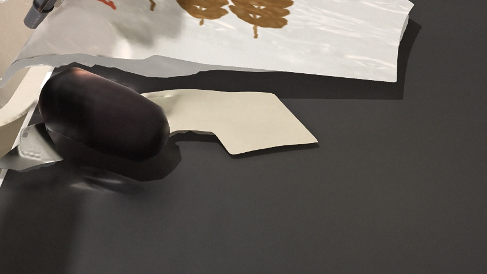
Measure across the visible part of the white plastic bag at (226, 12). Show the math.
Actual span ≈ 40.4 cm
Edges: (48, 15), (410, 10)
Apparent span = √((410 - 48)² + (15 - 10)²) = 362 px
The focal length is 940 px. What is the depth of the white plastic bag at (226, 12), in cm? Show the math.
Distance from the camera = focal length × actual span / apparent span = 940 × 40.4 / 362 = 104.9 cm
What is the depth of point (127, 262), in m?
0.829
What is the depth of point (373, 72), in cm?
100.0
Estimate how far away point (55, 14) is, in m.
0.955
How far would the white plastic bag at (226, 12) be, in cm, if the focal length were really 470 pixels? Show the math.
Distance from the camera = focal length × actual span / apparent span = 470 × 40.4 / 362 = 52.5 cm
